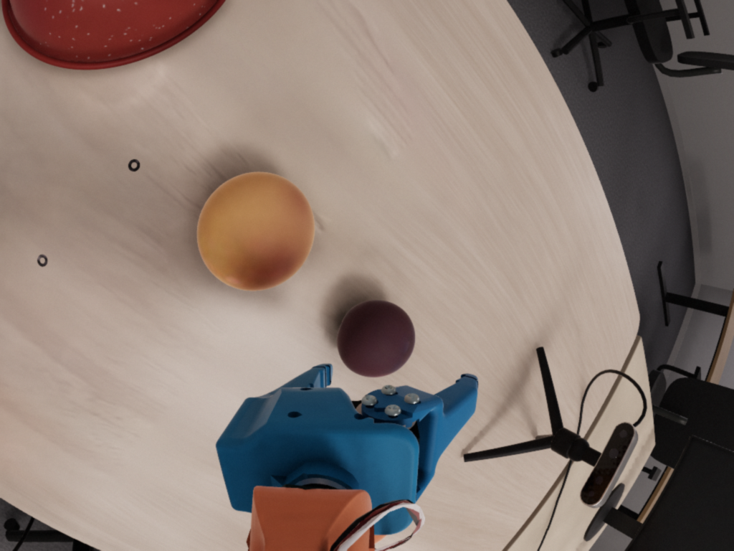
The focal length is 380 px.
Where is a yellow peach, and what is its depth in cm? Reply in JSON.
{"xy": [250, 239], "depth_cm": 16.6}
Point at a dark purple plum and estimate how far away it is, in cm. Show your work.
Location: (377, 343)
Endpoints: (336, 338), (415, 338)
Size in pixels = 415 - 336 = 79 px
True size ≈ 5.1 cm
Distance = focal length · true size / size in pixels = 380 · 5.1 / 79 = 24.5 cm
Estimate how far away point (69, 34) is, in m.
0.125
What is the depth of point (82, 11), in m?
0.116
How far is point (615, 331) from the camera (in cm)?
50.9
